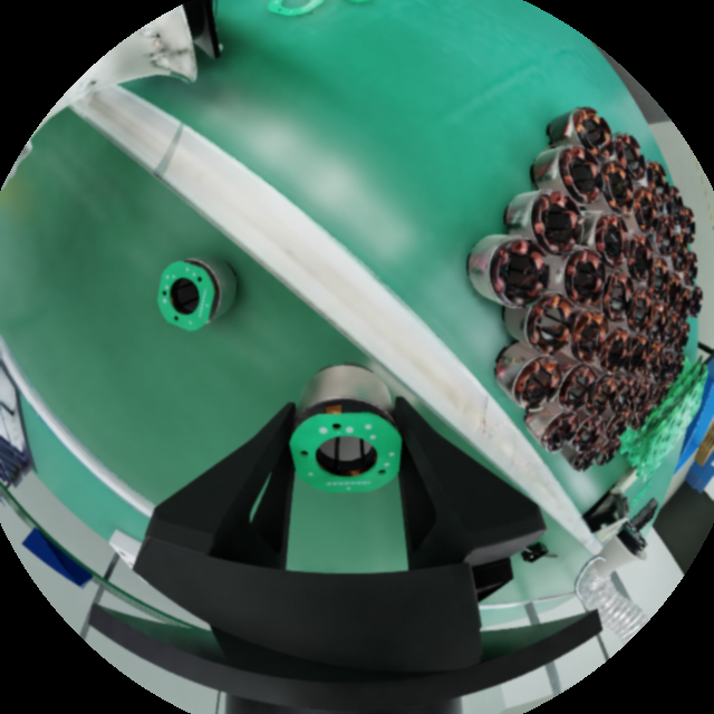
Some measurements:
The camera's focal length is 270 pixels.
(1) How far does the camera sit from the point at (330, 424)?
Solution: Approx. 89 millimetres.
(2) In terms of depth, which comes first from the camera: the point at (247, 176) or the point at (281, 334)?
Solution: The point at (247, 176).
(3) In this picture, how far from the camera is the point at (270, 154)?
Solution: Approx. 132 millimetres.
